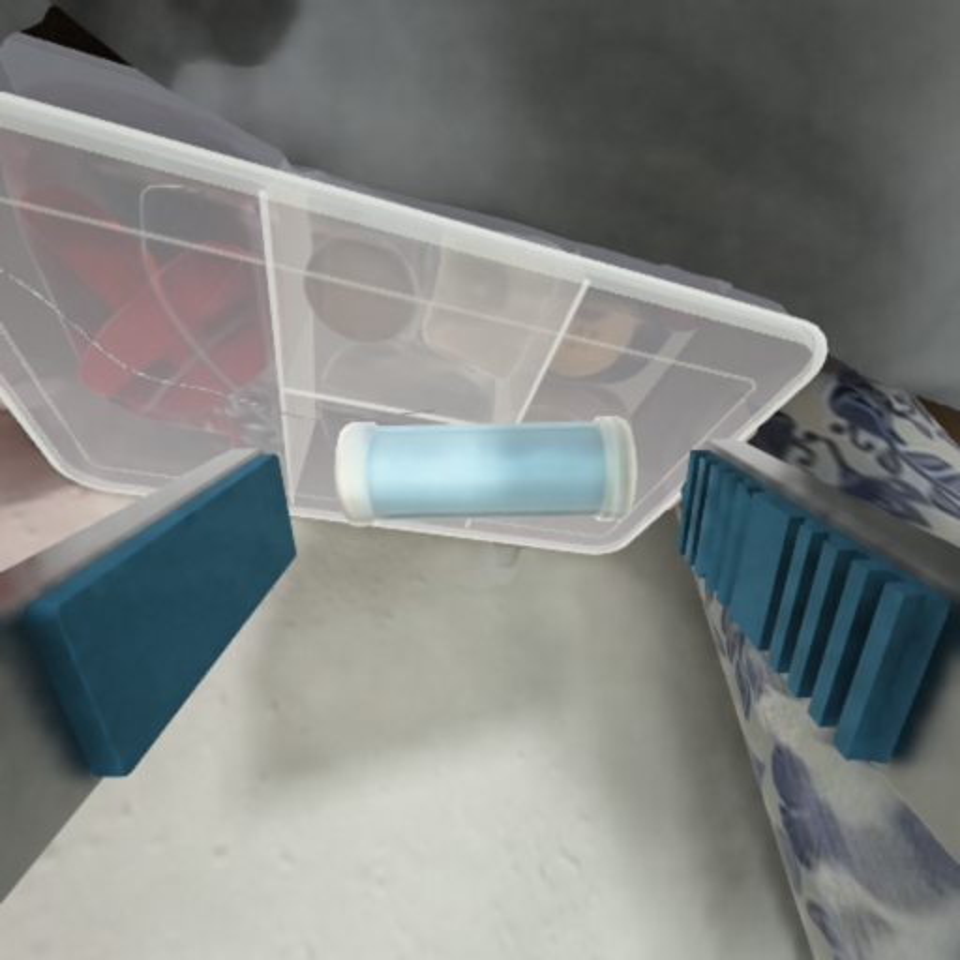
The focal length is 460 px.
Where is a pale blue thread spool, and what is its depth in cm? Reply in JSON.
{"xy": [585, 460], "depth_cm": 9.1}
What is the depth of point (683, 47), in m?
0.073
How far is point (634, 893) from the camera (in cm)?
10.9
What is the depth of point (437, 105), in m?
0.071
